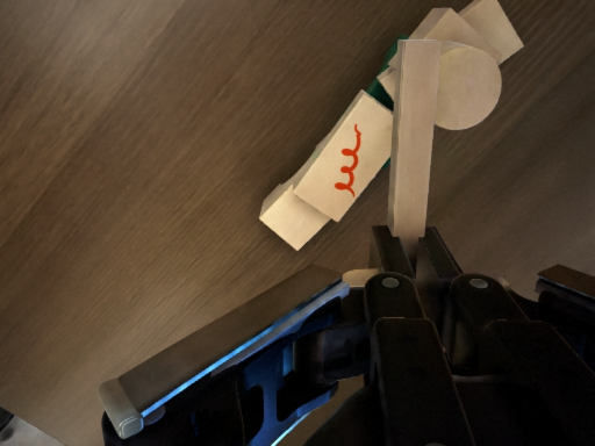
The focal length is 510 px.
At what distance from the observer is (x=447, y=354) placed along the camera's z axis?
0.130 meters

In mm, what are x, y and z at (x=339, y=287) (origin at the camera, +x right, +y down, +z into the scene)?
(10, 15, 118)

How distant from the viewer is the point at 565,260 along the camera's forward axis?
1.057 ft

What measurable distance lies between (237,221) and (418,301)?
21.1 centimetres

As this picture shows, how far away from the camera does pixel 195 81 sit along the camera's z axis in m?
0.283

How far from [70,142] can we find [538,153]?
0.270 meters

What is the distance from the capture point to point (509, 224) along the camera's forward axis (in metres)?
0.313

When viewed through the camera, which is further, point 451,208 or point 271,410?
point 451,208

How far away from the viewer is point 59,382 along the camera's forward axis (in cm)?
36.6

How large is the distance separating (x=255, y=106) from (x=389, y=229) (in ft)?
0.506

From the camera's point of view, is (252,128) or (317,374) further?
(252,128)

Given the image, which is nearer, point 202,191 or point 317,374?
point 317,374

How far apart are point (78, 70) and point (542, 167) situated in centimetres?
26.7

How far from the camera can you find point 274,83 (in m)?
0.282

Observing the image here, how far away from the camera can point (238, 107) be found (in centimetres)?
28.8

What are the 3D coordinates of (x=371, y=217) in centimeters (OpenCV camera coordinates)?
(4.5, -0.3, 31.3)

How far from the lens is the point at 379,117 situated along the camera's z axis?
0.802 ft

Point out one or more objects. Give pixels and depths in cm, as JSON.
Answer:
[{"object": "wooden brick", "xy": [404, 156], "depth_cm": 14.5}]
